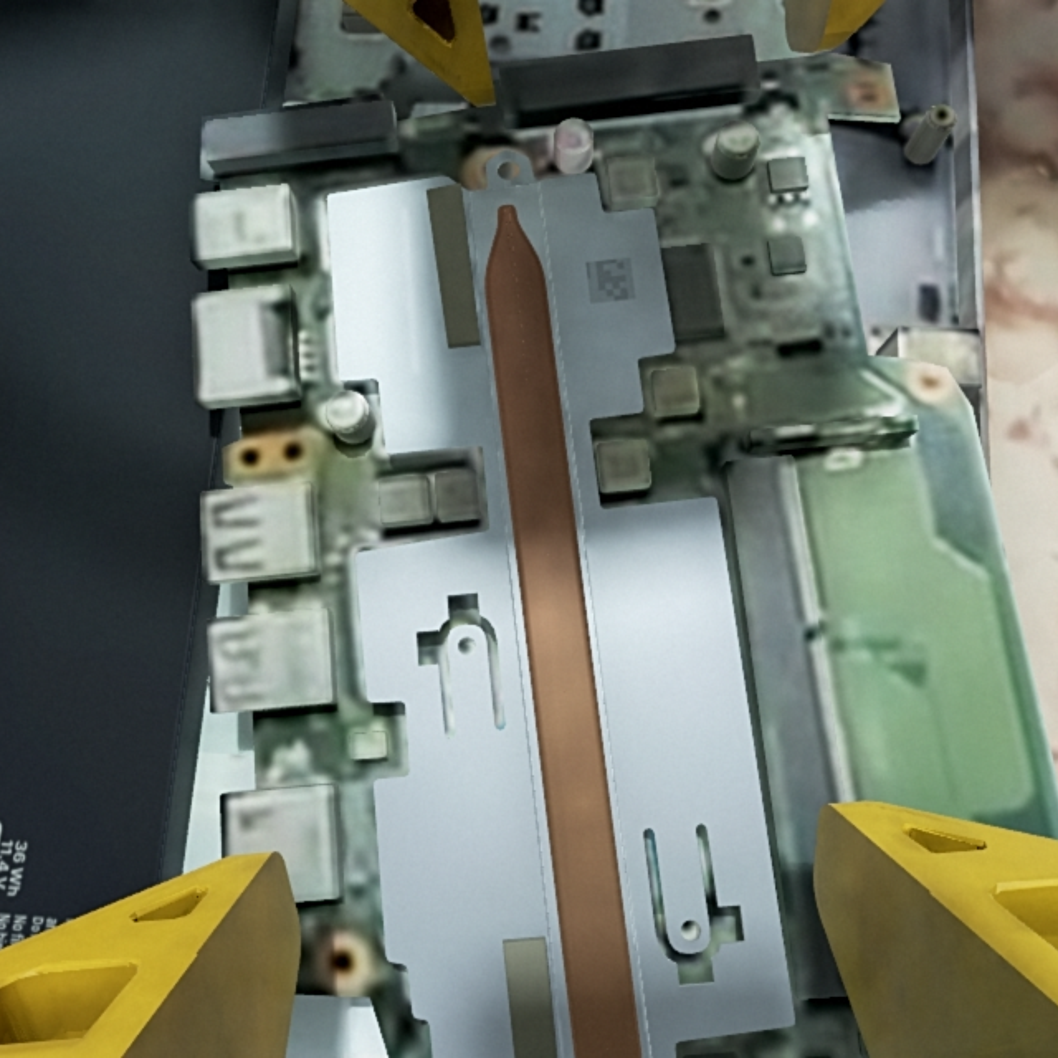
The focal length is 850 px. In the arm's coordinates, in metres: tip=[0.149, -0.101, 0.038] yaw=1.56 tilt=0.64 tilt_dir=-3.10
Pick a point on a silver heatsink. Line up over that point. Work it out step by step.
Silver heatsink: at (523, 381)
Spot straight below the gripper: (553, 847)
Error right in the image ≈ 0.001 m
Error up in the image ≈ 0.061 m
Image right, in the arm's axes = (cos(yaw), sin(yaw)) = (cos(1.56), sin(1.56)) = (0.011, 1.000)
Image up, in the arm's axes = (-sin(yaw), cos(yaw)) = (-1.000, 0.011)
Move = error right × image right + error up × image up = 0.001 × (0.011, 1.000) + 0.061 × (-1.000, 0.011) = (-0.061, 0.002) m
New position = tip + move = (0.149, -0.101) + (-0.061, 0.002) = (0.088, -0.099) m
Length of the move = √((-0.061)² + 0.002²) = 0.061 m
Already lined up (within 0.02 m)? 0.061 ≥ 0.02, so no
